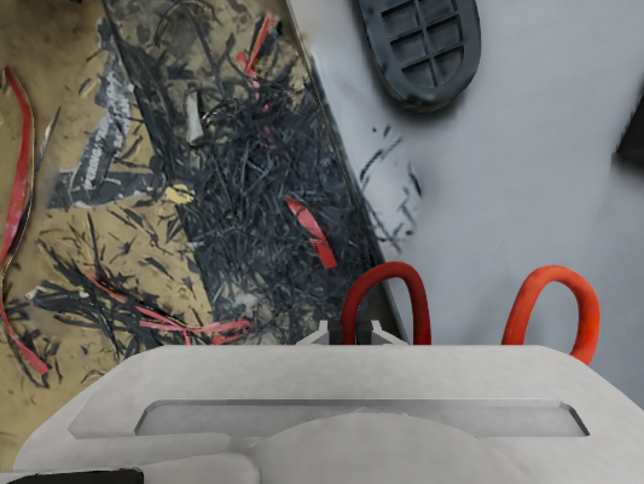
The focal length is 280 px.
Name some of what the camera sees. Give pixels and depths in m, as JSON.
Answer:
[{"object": "red handled shears", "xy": [541, 276], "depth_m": 0.164}, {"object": "red strip", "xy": [24, 162], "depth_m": 0.291}]

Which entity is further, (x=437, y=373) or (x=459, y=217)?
(x=459, y=217)

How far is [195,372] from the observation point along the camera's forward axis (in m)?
0.117

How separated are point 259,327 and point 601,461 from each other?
0.892 feet

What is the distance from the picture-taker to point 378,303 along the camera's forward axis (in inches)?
11.70

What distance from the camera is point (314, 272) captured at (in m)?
0.284

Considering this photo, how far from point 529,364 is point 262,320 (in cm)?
24.0

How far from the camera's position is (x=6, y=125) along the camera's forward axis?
29.0 centimetres

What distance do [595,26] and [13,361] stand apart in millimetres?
624

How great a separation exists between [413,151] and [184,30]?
239 millimetres

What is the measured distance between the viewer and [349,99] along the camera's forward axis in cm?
21.6

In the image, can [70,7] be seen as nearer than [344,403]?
No

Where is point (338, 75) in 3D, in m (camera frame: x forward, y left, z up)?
(0.214, -0.014, 0.126)

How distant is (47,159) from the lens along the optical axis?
0.293 metres

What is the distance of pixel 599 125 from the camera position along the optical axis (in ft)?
0.671

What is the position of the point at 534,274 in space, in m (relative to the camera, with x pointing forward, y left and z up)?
(0.167, -0.133, -0.020)

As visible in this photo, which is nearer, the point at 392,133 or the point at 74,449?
the point at 74,449

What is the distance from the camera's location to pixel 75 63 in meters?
0.276
